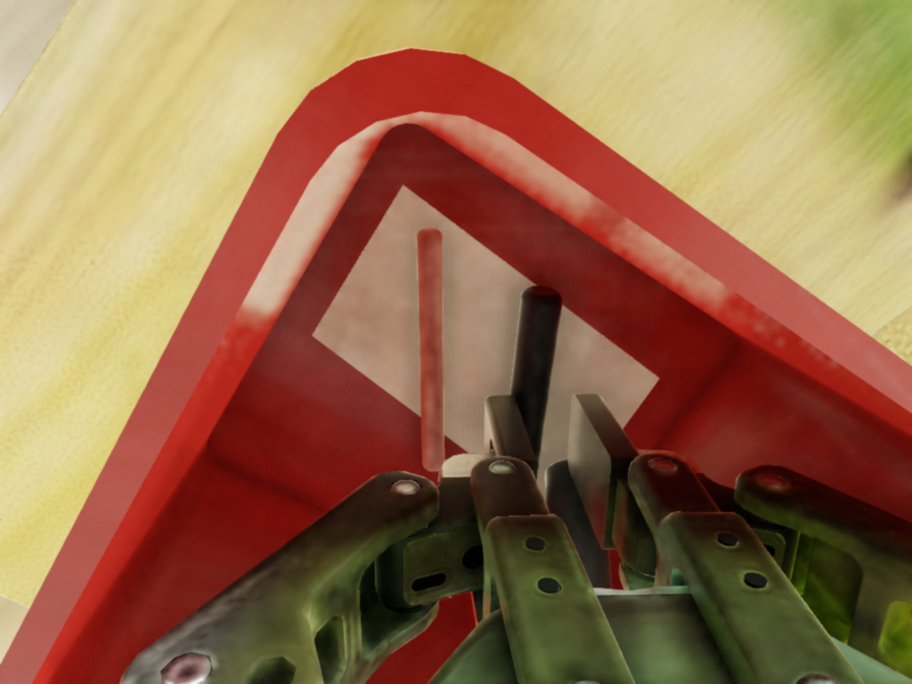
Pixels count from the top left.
Compared with the jaws, the point at (817, 188) is off to the right.
Compared with the jaws, the point at (37, 579) is off to the left.
The camera depth at the point at (37, 579) is 7.4 inches.
In the gripper's camera frame, the direction toward the point at (817, 188) is up.
Measured at the fingertips, my distance to the point at (562, 389) is 0.5 inches.
The approach depth from the fingertips to the point at (817, 188) is about 0.3 inches.
On the wrist cam picture, the point at (37, 579) is away from where the fingers aim, vertically, by 1.9 inches down.
